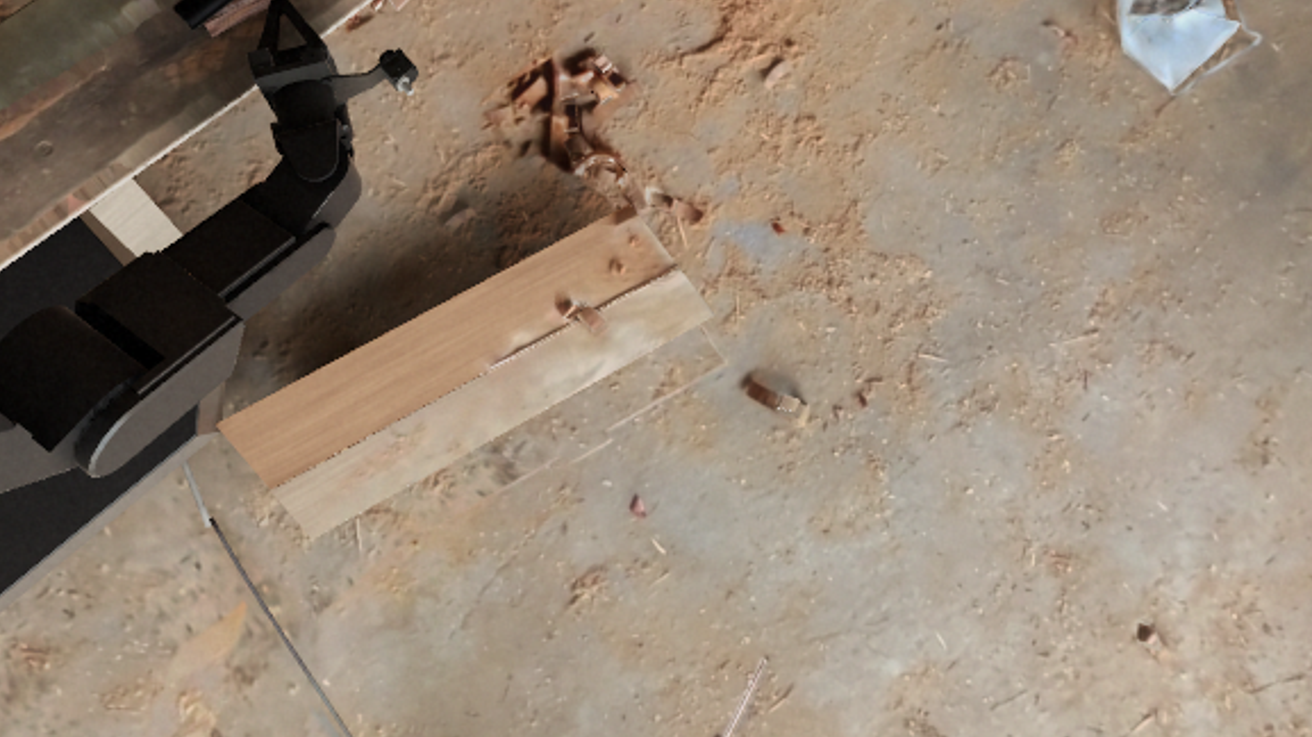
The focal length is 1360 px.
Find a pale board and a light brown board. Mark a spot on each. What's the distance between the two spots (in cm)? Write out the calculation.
Pale board: pixel (403, 451), depth ~ 163.1 cm
Light brown board: pixel (426, 358), depth ~ 163.7 cm
Gap across the image ~ 11.5 cm
Depth gap = 163.7 - 163.1 = 0.6 cm
Total distance = sqrt(gap across the image**2 + depth gap**2) = sqrt(11.5**2 + 0.6**2) = 11.5 cm
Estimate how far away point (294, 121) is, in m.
1.220
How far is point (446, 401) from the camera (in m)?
1.641
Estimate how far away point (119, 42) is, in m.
1.263
